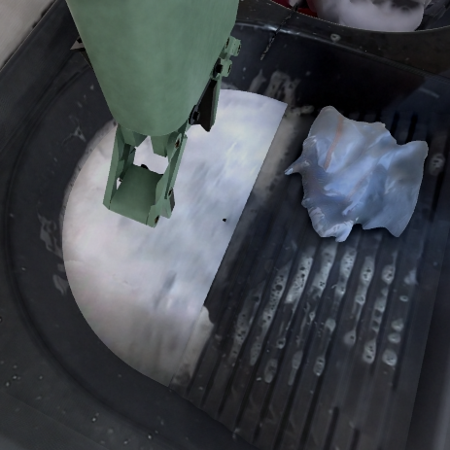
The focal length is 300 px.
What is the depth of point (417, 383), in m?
0.279
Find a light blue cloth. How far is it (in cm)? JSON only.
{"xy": [335, 157], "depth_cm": 36.6}
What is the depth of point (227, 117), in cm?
44.7
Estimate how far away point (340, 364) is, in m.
0.301
